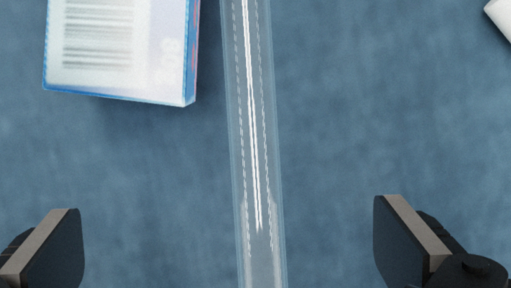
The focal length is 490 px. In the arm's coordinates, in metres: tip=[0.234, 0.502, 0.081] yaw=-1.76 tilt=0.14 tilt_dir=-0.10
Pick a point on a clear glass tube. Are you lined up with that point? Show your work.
Clear glass tube: pixel (254, 222)
Spot straight below the gripper: (231, 180)
Gap right in the image ~ 0.008 m
Gap up in the image ~ -0.012 m
Image right, in the arm's axes = (cos(yaw), sin(yaw)) = (cos(-1.76), sin(-1.76)) = (-0.188, -0.982)
Image up, in the arm's axes = (-sin(yaw), cos(yaw)) = (0.982, -0.188)
Move = gap right * image right + gap up * image up = 0.008 * (-0.188, -0.982) + (-0.012) * (0.982, -0.188) = (-0.013, -0.006) m
New position = tip + move = (0.234, 0.502) + (-0.013, -0.006) = (0.221, 0.496) m
Distance to move = sqrt((-0.013)**2 + (-0.006)**2) = 0.014 m
Lined up (within 0.02 m)? 0.014 < 0.02, so yes
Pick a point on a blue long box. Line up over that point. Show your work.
Blue long box: pixel (104, 15)
Spot straight below the gripper: (231, 180)
Gap right in the image ~ -0.037 m
Gap up in the image ~ 0.066 m
Image right, in the arm's axes = (cos(yaw), sin(yaw)) = (cos(-1.76), sin(-1.76)) = (-0.188, -0.982)
Image up, in the arm's axes = (-sin(yaw), cos(yaw)) = (0.982, -0.188)
Move = gap right * image right + gap up * image up = -0.037 * (-0.188, -0.982) + 0.066 * (0.982, -0.188) = (0.072, 0.024) m
New position = tip + move = (0.234, 0.502) + (0.072, 0.024) = (0.306, 0.526) m
Distance to move = sqrt(0.072**2 + 0.024**2) = 0.076 m
Lined up to begin with (within 0.02 m)? 0.076 >= 0.02, so no
